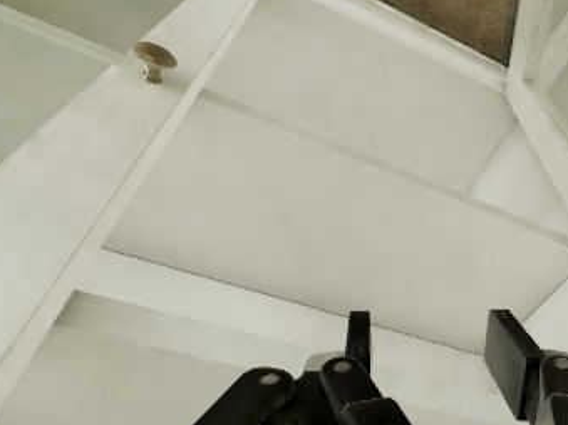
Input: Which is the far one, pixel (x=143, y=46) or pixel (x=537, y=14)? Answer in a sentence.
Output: Looking at pixel (x=143, y=46) and pixel (x=537, y=14), the one further back is pixel (x=537, y=14).
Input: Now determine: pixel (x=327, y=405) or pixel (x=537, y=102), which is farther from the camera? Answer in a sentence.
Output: Of pixel (x=327, y=405) and pixel (x=537, y=102), the one sitting further away is pixel (x=537, y=102).
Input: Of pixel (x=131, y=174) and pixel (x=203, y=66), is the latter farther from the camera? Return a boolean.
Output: true
